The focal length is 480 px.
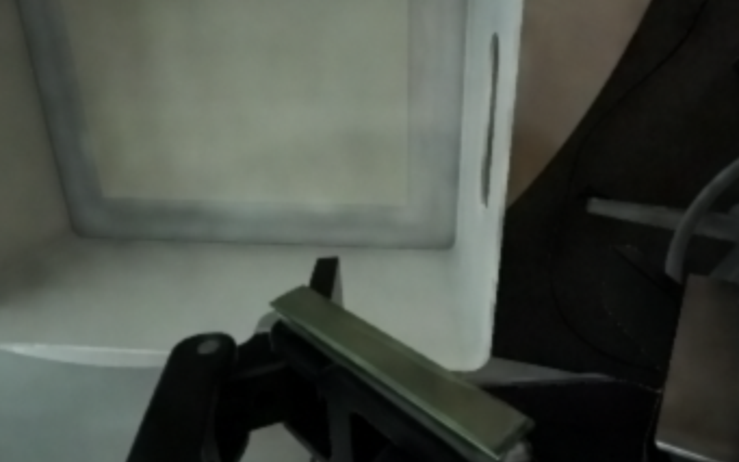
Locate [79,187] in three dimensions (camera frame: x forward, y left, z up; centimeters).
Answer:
(44.1, 26.3, 4.0)

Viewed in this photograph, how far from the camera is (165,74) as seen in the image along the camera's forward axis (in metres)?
0.381

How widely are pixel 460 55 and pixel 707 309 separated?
1.007 feet

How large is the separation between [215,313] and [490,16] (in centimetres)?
25.8

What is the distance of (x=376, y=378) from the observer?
84mm

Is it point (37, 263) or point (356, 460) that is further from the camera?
point (37, 263)

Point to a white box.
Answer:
[152, 150]

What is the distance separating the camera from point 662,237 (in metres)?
1.172

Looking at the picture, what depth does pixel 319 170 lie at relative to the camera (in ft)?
1.314

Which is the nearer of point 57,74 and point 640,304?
point 640,304

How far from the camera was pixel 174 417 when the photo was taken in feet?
0.288

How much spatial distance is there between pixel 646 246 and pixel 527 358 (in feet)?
1.407

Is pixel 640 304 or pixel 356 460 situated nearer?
pixel 356 460

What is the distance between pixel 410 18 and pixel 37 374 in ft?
3.587

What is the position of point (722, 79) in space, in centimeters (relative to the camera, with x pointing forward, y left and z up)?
(102.0, -75.9, 32.7)

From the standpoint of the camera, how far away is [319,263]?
15.0 centimetres

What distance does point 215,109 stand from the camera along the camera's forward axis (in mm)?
389

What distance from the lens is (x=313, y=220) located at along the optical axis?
0.428m
